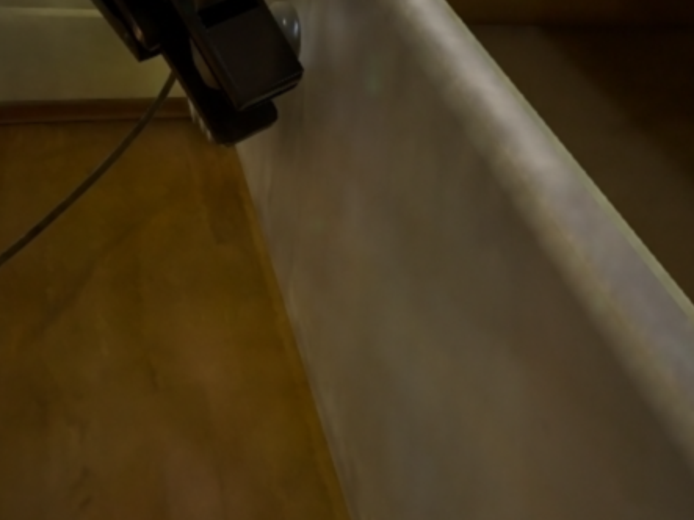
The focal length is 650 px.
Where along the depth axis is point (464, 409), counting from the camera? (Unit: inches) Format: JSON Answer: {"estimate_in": 4.9}
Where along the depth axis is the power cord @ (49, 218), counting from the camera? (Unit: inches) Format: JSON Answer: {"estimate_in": 26.4}
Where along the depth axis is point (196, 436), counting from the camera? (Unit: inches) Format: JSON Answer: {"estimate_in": 30.8}
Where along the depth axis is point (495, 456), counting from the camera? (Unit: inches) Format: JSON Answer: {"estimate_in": 4.5}
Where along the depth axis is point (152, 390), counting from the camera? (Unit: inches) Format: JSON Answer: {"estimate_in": 32.2}
